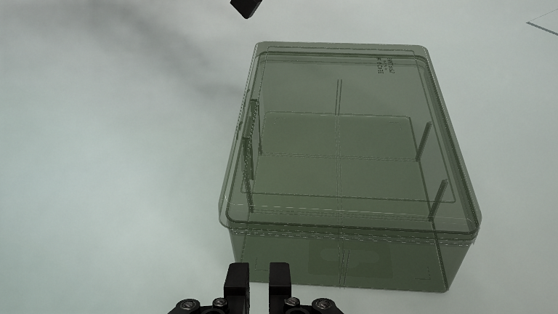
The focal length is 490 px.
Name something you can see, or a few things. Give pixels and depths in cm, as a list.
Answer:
- clear plastic box [395,193]: 21.9 cm

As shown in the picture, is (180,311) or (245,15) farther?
(245,15)

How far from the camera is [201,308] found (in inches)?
6.25

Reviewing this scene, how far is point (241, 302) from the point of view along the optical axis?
16.3 centimetres

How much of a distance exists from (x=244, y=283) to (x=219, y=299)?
0.53 inches

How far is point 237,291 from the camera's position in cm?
16.6

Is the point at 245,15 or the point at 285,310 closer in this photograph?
the point at 285,310

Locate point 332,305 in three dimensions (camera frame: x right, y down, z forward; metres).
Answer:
(0.017, 0.047, 0.154)

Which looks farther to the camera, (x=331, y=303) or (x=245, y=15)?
(x=245, y=15)

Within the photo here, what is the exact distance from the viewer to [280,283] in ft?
0.547

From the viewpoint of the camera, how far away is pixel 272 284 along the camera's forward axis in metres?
0.166

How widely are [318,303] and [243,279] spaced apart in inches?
1.14

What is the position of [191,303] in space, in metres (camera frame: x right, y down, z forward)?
(-0.028, 0.046, 0.154)

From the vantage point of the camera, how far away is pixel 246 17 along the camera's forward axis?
0.350 meters

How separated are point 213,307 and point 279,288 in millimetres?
24

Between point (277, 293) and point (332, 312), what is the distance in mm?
23

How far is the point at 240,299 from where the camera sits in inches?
6.46

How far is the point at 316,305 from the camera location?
0.154 metres
